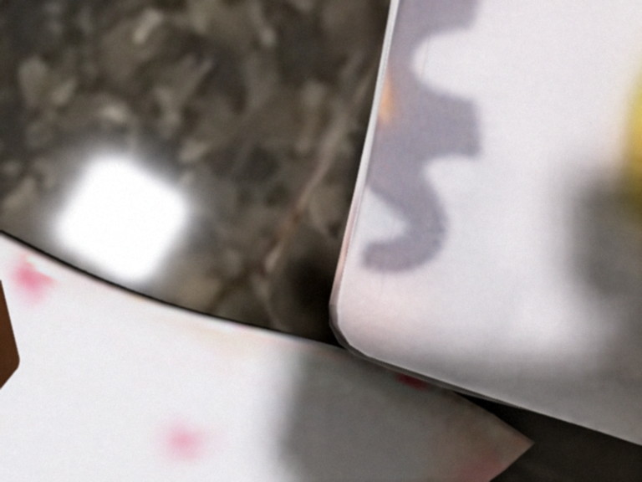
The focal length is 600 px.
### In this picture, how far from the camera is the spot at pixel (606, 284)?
roughly 10.7 centimeters

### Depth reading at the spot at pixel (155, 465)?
roughly 14.3 centimeters

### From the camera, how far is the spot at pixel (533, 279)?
roughly 10.8 centimeters

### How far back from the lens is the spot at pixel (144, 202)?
roughly 14.5 centimeters

